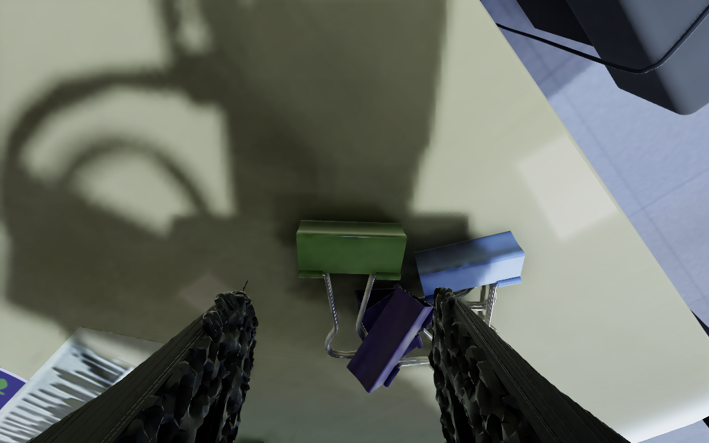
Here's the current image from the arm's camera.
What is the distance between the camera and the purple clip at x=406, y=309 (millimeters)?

Looks like 117 mm.

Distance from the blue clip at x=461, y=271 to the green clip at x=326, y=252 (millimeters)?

Around 42 mm.

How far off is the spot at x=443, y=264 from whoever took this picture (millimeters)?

The spot at x=443, y=264 sits about 116 mm away.

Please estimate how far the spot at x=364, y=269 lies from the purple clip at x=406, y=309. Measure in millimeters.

19 mm

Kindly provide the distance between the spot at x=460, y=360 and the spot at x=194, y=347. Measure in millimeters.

I get 47 mm.

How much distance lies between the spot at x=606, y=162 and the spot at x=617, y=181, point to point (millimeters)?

Close to 74 mm.

